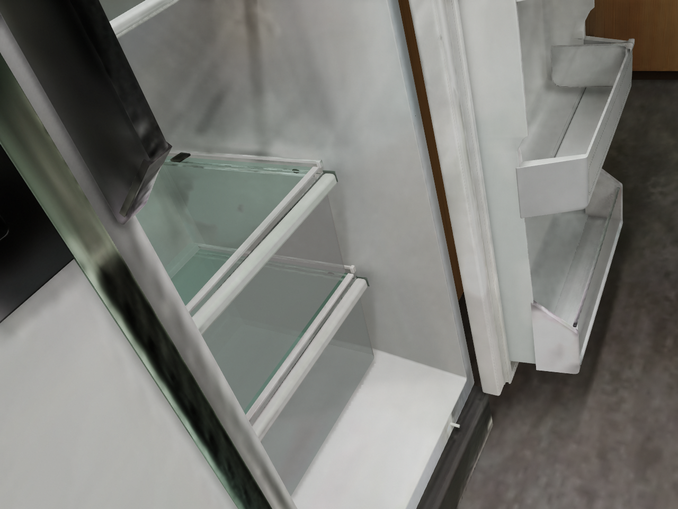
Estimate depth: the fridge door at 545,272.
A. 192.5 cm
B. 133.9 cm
B.
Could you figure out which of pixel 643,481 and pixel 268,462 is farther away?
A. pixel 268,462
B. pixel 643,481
B.
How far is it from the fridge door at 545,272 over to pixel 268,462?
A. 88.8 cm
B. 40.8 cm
A.
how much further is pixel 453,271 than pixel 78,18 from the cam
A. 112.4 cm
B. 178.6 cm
A.
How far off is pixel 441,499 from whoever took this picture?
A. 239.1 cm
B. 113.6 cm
B.
